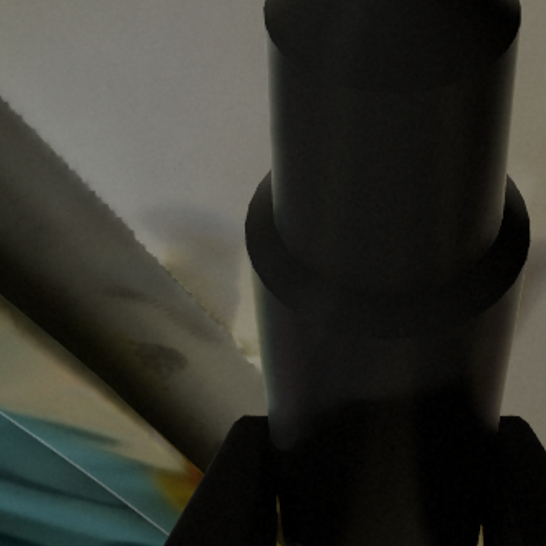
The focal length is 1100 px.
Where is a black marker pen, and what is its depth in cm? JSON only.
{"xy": [387, 32], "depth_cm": 5.6}
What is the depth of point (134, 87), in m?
0.17
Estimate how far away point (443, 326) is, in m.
0.07
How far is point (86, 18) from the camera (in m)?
0.16
